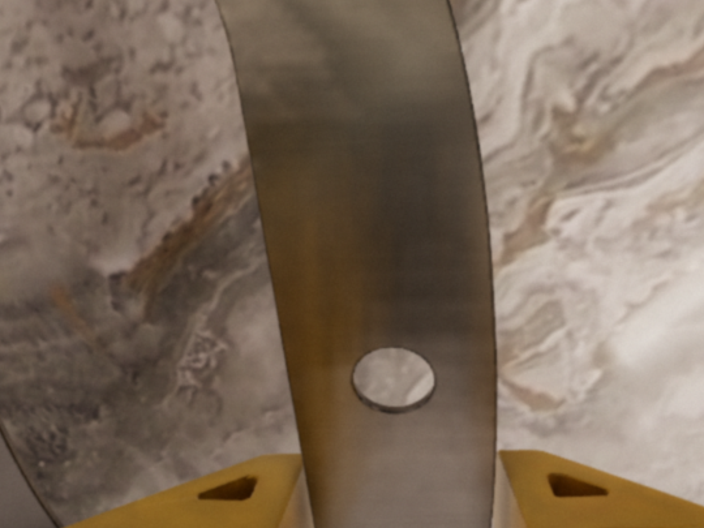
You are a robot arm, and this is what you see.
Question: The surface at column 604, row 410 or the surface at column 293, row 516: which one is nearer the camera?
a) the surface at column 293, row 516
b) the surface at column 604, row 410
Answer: a

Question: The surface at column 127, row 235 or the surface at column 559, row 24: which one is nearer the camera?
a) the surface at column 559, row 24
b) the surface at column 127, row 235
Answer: a

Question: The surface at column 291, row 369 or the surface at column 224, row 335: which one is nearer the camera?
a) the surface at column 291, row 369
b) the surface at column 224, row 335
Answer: a

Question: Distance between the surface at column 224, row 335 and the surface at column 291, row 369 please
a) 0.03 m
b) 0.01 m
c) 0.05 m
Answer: c

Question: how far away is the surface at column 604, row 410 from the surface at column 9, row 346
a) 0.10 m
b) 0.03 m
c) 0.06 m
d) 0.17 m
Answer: a

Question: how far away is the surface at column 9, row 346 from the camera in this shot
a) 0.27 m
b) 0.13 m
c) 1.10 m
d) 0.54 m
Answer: b

